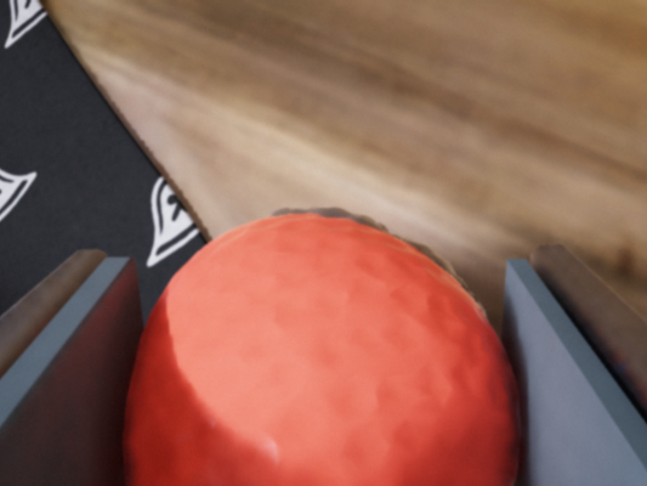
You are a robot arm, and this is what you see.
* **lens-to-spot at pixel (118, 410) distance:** 68 millimeters.
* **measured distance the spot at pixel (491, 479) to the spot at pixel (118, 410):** 36 millimeters.
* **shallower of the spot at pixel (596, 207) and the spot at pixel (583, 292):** The spot at pixel (583, 292).
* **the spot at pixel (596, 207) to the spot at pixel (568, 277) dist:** 51 millimeters.
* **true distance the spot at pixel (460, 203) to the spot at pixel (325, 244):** 59 millimeters.
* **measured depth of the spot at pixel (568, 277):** 65 millimeters.
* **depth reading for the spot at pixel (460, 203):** 118 millimeters.
